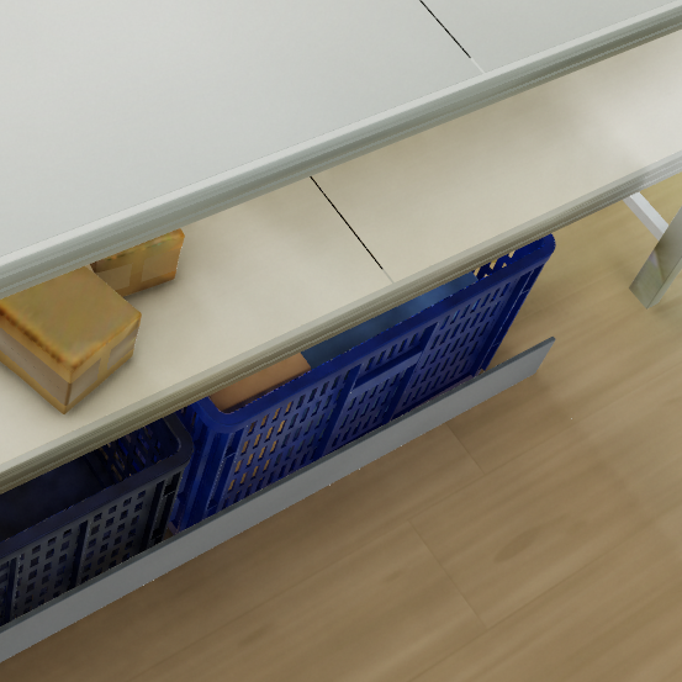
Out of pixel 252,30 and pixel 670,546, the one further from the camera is pixel 670,546.
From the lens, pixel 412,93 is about 1.37 m away.
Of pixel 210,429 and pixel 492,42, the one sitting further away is pixel 210,429.
